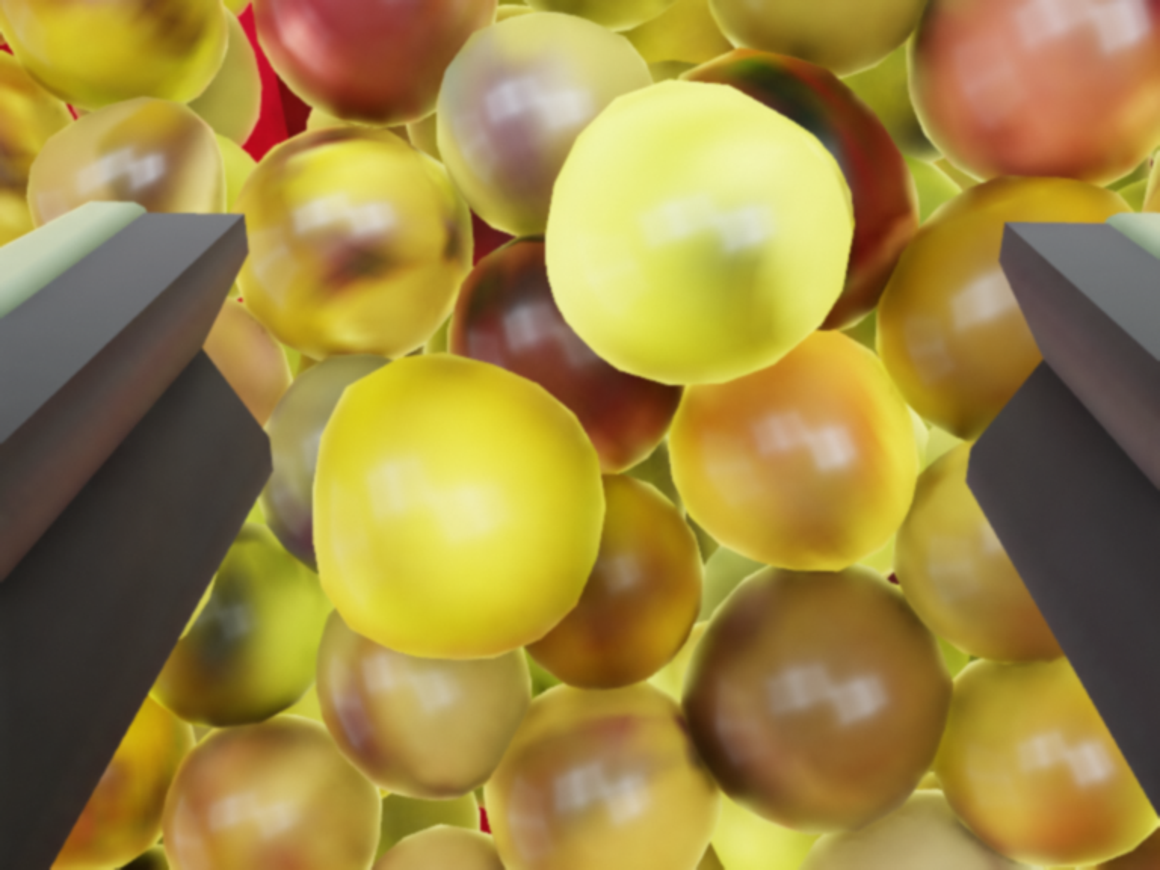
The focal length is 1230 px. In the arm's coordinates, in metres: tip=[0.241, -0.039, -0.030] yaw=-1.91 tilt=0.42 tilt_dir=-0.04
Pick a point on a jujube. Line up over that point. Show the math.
Jujube: pixel (697, 275)
Where the gripper would land: (657, 347)
Error right in the picture ≈ 0.005 m
Error up in the picture ≈ 0.007 m
Picture right, in the arm's axes = (cos(yaw), sin(yaw)) = (cos(-1.91), sin(-1.91)) = (-0.333, -0.943)
Picture up, in the arm's axes = (-sin(yaw), cos(yaw)) = (0.943, -0.333)
Move = error right · picture right + error up · picture up = 0.005 · (-0.333, -0.943) + 0.007 · (0.943, -0.333) = (0.005, -0.007) m
Goal = tip + move = (0.241, -0.039) + (0.005, -0.007) = (0.246, -0.046) m
Distance to move = √(0.005² + (-0.007)²) = 0.009 m
Lined up already (within 0.02 m)? 0.009 < 0.02, so yes
